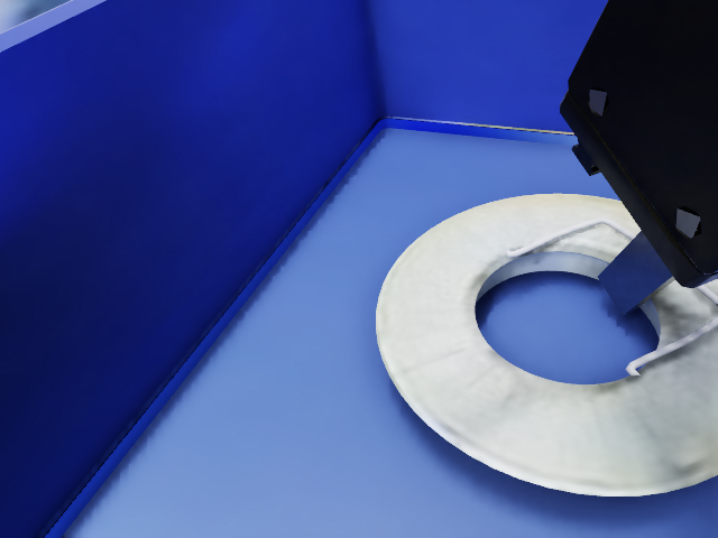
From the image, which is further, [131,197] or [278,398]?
[278,398]

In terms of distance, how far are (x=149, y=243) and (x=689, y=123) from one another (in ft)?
0.50

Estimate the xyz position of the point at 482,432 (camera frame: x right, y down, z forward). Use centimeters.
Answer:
(3.5, 4.6, 15.6)

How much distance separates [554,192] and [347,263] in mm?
104

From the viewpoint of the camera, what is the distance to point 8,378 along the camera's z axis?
145mm

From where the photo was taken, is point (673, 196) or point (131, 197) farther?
point (131, 197)

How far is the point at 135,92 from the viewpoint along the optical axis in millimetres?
164

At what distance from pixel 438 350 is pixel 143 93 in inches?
4.74

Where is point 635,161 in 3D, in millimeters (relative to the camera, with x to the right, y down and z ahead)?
(47, -18, 96)

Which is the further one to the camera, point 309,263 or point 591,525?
point 309,263

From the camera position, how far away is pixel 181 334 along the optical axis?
0.20m

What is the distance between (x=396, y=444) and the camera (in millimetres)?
177

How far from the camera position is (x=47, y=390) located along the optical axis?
0.16 metres

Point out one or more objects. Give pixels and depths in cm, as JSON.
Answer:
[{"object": "bent wire", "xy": [581, 226], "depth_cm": 21.0}]

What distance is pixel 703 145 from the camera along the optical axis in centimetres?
8.1

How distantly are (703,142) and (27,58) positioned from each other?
0.470 ft

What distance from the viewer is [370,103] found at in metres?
0.31

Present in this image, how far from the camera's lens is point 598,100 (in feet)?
0.33
